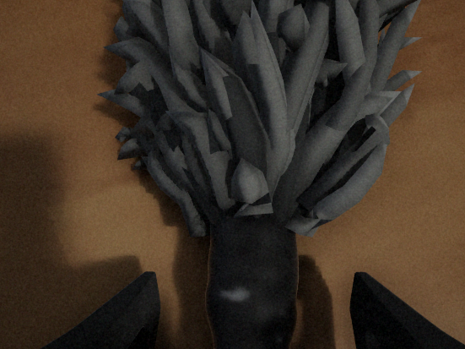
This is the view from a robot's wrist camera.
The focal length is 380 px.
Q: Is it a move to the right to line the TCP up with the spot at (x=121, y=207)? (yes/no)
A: No
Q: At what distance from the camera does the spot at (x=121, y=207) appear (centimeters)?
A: Looks like 13.6 cm.
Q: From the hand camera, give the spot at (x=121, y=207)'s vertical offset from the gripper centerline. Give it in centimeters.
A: Estimate: 0.6 cm up.
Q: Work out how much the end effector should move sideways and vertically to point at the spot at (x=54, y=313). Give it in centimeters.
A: Move 6.4 cm to the left and 1.7 cm down.
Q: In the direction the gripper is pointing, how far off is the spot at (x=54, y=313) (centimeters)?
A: 0.5 cm or so.
